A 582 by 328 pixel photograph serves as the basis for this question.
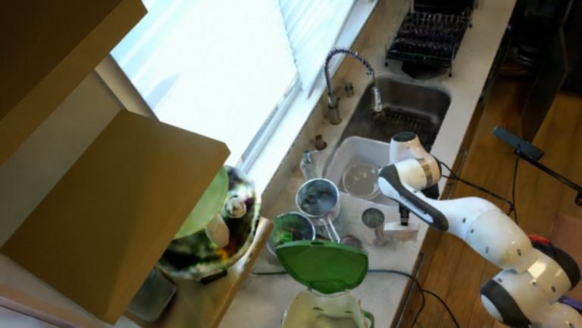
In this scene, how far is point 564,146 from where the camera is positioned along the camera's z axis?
102.76 inches

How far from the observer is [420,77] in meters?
1.974

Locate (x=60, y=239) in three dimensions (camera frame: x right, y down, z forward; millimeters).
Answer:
(-449, 147, 802)

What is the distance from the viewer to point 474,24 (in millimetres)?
2104

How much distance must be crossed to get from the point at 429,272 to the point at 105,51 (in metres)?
2.230

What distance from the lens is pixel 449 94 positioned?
1892 millimetres

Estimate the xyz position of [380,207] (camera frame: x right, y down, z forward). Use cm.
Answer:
(35.8, 17.5, 165.5)

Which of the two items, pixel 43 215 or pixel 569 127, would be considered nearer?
pixel 43 215

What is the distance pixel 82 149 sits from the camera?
3.022ft

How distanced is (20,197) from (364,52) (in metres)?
1.758

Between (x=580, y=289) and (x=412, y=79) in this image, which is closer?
(x=412, y=79)

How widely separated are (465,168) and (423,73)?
3.196ft

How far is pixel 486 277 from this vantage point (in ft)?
7.489

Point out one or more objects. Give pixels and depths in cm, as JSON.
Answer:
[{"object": "steel pot", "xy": [320, 201], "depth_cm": 172.2}, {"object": "lidded bin", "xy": [314, 271], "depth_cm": 126.8}, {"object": "dish rack", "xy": [423, 55], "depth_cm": 193.0}]

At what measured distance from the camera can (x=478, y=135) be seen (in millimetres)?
2796

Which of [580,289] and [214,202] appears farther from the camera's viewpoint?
[580,289]

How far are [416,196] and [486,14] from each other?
1527 mm

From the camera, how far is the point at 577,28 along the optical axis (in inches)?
93.03
